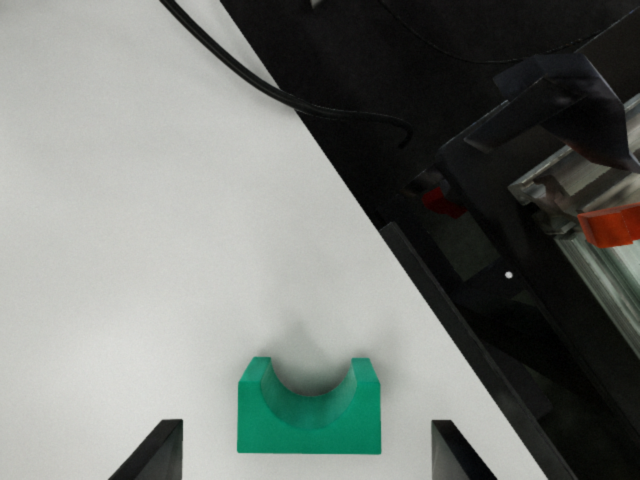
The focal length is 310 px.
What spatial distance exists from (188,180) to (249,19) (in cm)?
102.9

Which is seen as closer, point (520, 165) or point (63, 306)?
point (63, 306)

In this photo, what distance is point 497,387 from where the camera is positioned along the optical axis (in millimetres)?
188

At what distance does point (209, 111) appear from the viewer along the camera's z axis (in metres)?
0.166

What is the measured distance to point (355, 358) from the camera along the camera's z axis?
159mm

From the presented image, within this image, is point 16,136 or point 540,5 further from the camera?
point 540,5

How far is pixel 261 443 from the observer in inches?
5.11

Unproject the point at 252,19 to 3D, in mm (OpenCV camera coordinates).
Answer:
(-206, -671, 958)

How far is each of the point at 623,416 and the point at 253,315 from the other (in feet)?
0.805

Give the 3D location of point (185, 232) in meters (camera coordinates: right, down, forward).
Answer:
(-0.070, -0.004, 0.164)

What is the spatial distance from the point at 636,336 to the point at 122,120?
318 millimetres

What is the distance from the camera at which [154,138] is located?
0.544ft

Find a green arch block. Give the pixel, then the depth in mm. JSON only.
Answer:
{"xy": [334, 428], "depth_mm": 130}

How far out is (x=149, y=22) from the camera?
0.549ft

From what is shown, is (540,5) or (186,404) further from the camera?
(540,5)

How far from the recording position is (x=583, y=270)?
0.193 m

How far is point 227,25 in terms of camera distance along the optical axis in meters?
0.167

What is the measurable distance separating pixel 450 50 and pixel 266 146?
1.031 m
